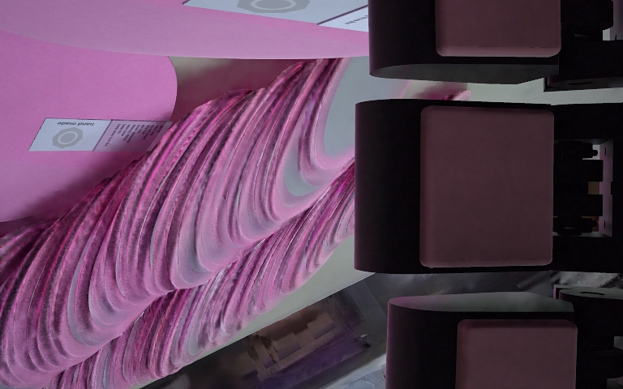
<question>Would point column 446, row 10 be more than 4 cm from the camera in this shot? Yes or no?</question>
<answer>yes</answer>
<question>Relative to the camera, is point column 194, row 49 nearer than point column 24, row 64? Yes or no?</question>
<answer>yes</answer>
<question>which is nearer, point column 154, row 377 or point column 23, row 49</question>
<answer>point column 23, row 49</answer>
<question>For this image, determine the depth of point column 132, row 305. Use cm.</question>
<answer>roughly 46.7 cm</answer>
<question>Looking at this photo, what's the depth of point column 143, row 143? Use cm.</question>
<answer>roughly 41.3 cm</answer>
